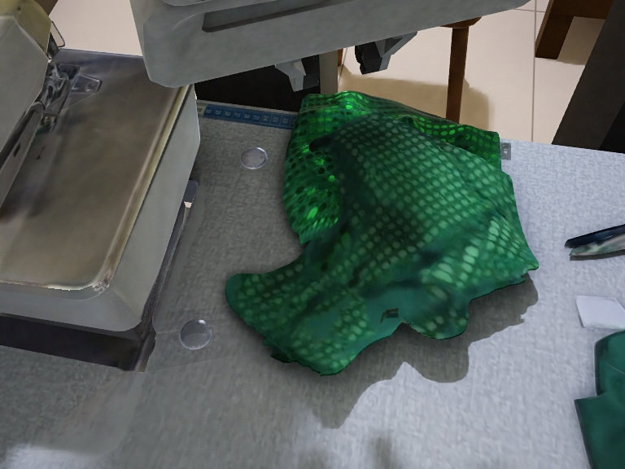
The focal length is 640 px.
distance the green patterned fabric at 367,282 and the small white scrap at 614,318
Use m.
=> 0.196
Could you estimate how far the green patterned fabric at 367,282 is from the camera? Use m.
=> 0.511
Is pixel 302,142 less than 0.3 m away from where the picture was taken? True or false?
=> false
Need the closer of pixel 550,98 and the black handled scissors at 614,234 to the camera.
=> black handled scissors at 614,234
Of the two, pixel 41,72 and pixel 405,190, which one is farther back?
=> pixel 405,190
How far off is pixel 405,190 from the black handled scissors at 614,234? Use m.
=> 0.182
